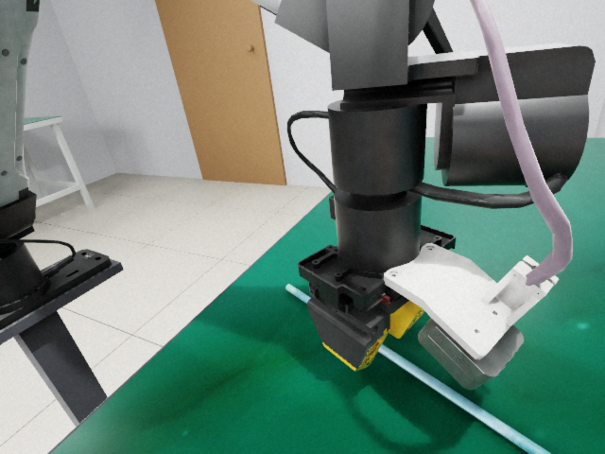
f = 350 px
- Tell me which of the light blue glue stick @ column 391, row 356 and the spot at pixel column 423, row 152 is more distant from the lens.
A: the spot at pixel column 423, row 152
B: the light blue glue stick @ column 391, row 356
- B: the light blue glue stick @ column 391, row 356
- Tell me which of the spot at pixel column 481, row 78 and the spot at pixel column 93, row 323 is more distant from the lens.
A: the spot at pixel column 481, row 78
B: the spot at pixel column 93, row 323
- B: the spot at pixel column 93, row 323
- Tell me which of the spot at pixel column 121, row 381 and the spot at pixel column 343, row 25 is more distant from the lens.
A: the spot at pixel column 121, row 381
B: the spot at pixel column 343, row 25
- A: the spot at pixel column 121, row 381
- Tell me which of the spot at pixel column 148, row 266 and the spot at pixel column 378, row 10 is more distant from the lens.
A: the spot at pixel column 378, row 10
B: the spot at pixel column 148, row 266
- B: the spot at pixel column 148, row 266
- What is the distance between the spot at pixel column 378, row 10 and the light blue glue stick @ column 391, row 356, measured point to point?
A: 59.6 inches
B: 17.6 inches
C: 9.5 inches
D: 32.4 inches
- C: 9.5 inches
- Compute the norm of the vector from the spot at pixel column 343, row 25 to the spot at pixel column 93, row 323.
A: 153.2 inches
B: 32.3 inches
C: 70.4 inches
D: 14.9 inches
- C: 70.4 inches
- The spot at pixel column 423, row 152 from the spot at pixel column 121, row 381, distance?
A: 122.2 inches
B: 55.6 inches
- B: 55.6 inches
